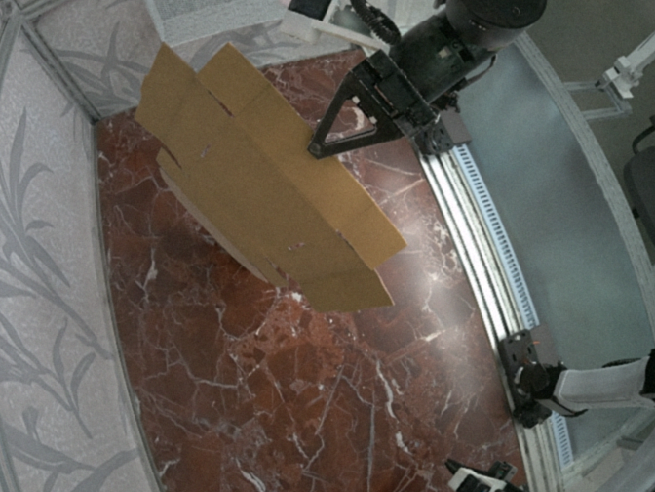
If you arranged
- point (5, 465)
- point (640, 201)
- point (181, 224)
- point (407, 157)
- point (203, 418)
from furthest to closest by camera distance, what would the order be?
point (640, 201) → point (407, 157) → point (181, 224) → point (203, 418) → point (5, 465)

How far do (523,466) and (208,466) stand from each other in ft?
2.11

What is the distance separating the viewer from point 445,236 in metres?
0.73

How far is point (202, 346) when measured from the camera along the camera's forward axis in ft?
2.12

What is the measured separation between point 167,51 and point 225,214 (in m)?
0.21

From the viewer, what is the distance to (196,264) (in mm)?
688

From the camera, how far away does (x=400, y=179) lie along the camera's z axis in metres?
0.77

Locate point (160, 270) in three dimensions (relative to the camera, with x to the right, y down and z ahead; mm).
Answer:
(-330, 49, 679)

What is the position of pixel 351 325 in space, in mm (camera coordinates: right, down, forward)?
(45, 147, 674)

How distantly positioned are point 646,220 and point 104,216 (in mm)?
1890

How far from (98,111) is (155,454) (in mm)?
832

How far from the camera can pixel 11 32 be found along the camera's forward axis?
1.318 ft

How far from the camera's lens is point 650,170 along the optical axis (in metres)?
1.20

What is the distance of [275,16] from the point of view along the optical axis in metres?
0.63

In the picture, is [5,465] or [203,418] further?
[203,418]

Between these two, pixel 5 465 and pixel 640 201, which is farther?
pixel 640 201

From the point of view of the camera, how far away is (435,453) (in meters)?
0.61
